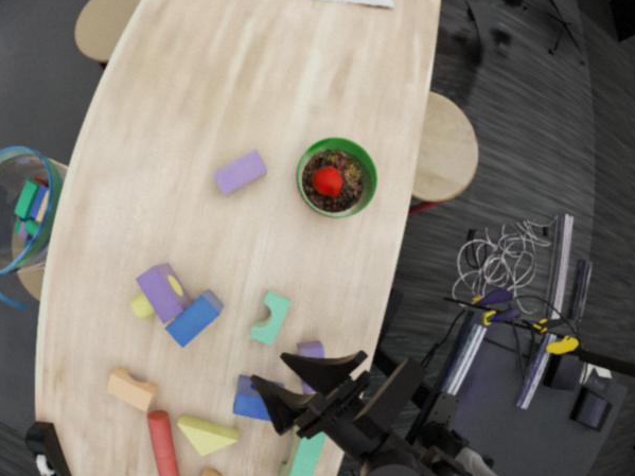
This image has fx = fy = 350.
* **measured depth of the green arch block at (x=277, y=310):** 51.0cm.
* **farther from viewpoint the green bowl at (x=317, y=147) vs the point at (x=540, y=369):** The point at (x=540, y=369).
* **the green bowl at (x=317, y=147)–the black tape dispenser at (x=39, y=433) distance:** 70.9cm.
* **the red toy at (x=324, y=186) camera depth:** 49.8cm.
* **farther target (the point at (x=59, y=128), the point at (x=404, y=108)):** The point at (x=59, y=128).
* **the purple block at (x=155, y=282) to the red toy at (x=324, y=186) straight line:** 27.6cm.
